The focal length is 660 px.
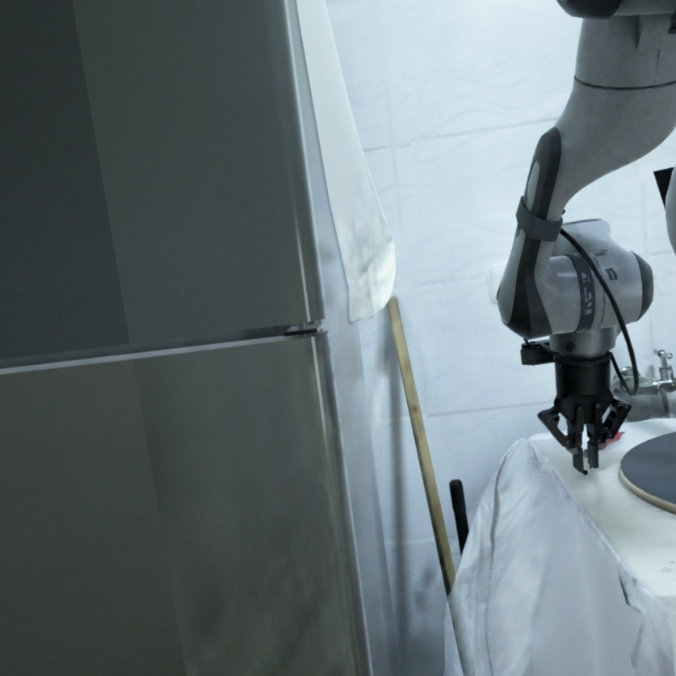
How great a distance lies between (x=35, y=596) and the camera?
63.9 cm

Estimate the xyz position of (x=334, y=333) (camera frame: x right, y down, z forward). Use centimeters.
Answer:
(-0.4, -0.5, 77.5)

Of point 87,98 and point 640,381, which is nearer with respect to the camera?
point 87,98

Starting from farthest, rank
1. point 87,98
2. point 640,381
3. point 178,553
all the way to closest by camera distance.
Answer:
point 640,381, point 178,553, point 87,98

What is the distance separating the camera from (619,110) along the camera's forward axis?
2.127 ft

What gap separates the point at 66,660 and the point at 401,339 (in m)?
0.783

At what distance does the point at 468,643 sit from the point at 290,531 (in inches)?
23.50

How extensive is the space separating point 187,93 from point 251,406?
28.2 cm

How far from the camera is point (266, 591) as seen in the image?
0.625 m

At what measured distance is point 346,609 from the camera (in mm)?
627

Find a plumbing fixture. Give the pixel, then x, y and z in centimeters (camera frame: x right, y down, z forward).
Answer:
[645,387], at (56.6, 9.1, 120.8)

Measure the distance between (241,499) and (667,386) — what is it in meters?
0.913

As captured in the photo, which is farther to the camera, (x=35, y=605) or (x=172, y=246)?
(x=35, y=605)

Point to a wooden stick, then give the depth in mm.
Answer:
(409, 386), 1211 mm

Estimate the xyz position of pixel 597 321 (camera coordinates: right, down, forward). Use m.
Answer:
(0.314, -0.019, 0.797)

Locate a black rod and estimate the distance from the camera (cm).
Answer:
(463, 530), 116.1 cm

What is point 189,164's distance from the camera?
583mm

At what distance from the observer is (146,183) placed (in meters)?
0.585

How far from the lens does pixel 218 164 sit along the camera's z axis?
58.2 cm

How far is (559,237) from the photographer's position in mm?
875
